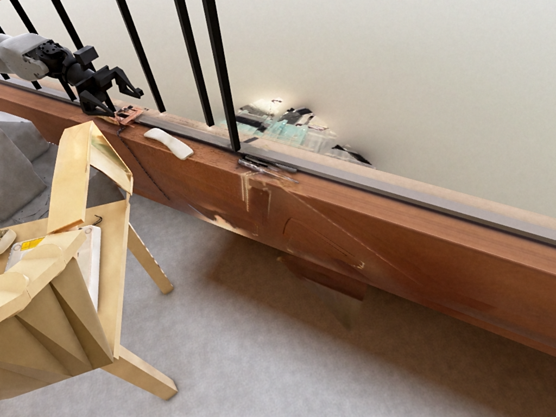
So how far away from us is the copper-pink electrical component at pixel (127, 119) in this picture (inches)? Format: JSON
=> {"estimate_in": 40.0}
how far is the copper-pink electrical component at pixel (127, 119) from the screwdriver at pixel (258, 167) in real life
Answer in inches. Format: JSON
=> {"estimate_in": 19.6}
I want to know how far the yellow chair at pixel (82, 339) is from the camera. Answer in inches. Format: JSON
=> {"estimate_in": 17.9}
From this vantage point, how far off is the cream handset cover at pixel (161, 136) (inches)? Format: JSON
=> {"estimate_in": 37.6}
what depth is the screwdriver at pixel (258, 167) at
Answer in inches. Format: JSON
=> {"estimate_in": 34.0}
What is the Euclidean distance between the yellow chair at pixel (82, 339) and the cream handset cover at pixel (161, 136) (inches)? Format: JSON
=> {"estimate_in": 25.7}
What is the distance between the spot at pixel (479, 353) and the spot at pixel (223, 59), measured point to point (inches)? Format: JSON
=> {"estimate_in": 41.3}
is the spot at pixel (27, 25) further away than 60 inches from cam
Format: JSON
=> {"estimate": false}
